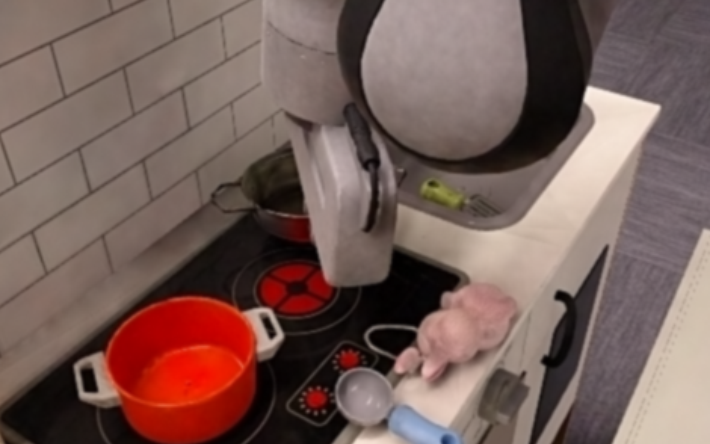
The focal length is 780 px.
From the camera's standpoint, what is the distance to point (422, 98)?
0.288 meters

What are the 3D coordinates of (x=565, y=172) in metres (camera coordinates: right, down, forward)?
(0.181, -0.042, 0.671)

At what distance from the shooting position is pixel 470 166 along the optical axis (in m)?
0.308

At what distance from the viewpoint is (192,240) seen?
603 mm

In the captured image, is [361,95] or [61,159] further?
[61,159]

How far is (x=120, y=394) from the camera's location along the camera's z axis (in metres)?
0.432

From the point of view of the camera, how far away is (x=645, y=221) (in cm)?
164.7

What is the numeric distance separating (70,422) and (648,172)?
5.196ft

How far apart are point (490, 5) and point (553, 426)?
75.8cm

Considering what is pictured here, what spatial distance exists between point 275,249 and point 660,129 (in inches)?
62.85

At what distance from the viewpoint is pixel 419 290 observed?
1.810 ft

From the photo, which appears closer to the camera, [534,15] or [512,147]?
[534,15]

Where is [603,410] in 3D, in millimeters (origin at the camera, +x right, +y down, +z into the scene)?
(403, 305, 1262)

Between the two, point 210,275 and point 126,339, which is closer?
point 126,339

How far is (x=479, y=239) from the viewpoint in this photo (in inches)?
23.70

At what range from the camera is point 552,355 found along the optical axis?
72.6 cm

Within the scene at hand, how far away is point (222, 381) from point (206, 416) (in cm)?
5.1

